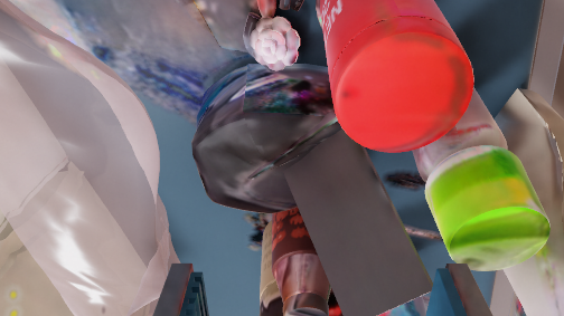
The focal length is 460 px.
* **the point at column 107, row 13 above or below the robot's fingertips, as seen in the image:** above
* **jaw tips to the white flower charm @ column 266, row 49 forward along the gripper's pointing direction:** 5 in
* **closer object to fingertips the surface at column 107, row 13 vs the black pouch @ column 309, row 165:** the black pouch @ column 309, row 165
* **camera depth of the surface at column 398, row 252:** 8 in
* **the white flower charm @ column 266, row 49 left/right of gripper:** left
